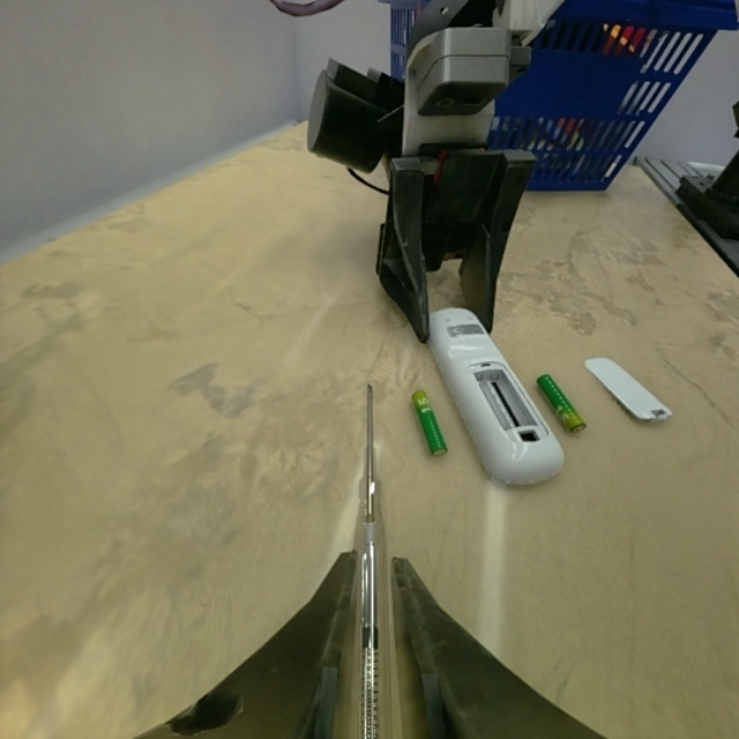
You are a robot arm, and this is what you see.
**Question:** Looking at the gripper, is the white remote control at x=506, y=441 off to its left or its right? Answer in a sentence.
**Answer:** The white remote control is positioned to the gripper's right.

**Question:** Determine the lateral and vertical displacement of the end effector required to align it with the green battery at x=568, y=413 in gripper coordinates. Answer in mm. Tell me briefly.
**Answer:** Move 127 mm to the right and 18 mm down.

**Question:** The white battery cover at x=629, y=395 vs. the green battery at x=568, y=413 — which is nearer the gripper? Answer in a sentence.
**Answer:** Of the white battery cover and the green battery at x=568, y=413, the manipulator's fingertips sit nearer to the green battery.

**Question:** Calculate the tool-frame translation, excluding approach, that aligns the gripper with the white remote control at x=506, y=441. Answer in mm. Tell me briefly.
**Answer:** Move 75 mm to the right and 14 mm down.

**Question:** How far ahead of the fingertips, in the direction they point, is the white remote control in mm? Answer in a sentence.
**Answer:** For the fingertips to be even with the white remote control, the arm must advance 73 mm.

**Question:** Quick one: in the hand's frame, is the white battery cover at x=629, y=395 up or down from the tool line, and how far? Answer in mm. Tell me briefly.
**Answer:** Shift 18 mm down.

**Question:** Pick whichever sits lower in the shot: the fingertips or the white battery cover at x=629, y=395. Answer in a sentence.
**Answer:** In the shot, the fingertips appear lower than the white battery cover at x=629, y=395.

